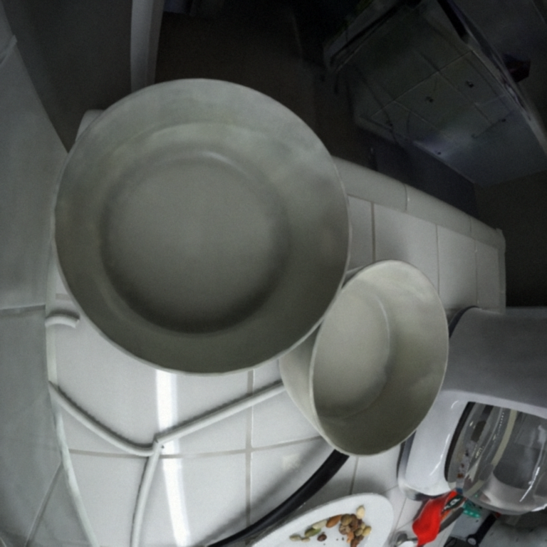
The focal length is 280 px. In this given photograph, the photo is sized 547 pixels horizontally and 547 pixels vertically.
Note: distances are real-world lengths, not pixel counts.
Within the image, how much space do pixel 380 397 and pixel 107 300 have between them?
211mm

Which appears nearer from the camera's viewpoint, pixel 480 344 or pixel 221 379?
pixel 221 379

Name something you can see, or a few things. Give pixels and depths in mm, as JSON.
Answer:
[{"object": "white rod", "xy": [266, 394], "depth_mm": 182}, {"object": "large grey-white bowl", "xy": [234, 230], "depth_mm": 183}, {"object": "small off-white bowl", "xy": [388, 344], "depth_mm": 222}, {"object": "long black curved handle", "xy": [340, 457], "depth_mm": 181}]

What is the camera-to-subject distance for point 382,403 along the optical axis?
19.6 cm

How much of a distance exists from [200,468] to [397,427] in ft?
0.48

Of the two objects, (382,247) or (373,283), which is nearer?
(373,283)

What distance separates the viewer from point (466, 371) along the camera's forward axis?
206mm

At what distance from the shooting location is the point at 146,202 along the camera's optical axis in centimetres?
16.1

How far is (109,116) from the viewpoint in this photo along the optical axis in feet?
0.32

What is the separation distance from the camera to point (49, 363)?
129mm

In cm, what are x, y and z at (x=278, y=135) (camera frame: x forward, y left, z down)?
(15.1, -0.3, -8.2)

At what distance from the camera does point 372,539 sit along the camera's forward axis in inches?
7.93

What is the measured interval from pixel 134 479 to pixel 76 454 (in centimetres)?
4.6

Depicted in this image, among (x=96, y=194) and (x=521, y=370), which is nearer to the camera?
(x=96, y=194)

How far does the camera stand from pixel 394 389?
0.657 ft

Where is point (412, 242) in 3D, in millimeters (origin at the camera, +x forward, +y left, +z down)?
(263, -146, -32)

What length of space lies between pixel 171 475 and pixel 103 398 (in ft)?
0.25

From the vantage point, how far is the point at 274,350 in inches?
4.84
